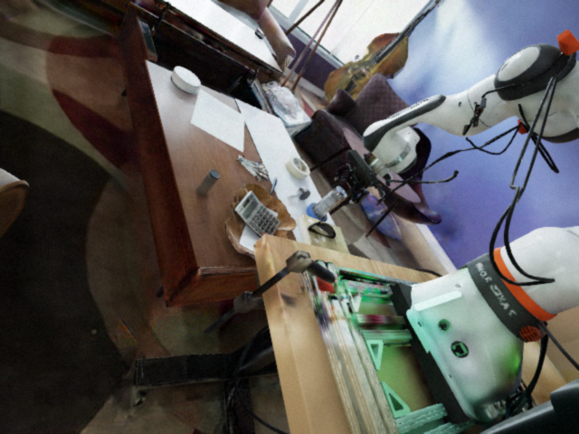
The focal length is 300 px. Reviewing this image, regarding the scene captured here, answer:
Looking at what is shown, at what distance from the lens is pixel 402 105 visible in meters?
2.568

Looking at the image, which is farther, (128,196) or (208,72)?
(208,72)

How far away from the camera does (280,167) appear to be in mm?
1267

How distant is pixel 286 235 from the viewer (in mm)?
930

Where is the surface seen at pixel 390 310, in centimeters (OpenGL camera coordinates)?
(18.9, -17.5, -55.7)

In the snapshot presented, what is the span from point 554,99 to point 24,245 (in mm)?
1321

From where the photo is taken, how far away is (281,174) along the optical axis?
1244 millimetres

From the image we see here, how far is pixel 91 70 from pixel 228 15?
75.2cm

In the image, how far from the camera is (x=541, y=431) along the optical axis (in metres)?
0.287

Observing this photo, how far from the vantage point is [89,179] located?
3.685ft

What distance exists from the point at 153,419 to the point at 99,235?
60.0 centimetres

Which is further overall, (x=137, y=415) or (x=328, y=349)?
(x=137, y=415)

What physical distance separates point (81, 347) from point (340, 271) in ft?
2.571

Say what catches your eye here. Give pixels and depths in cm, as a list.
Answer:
- grey calculator [253, 219]: 88.8 cm
- white paper sheet [215, 125]: 114.0 cm

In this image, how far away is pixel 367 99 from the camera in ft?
8.687

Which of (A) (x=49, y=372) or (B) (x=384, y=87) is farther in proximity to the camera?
(B) (x=384, y=87)

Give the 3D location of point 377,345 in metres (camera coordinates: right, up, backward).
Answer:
(0.120, -0.176, -0.407)

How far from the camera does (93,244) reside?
99.2 centimetres
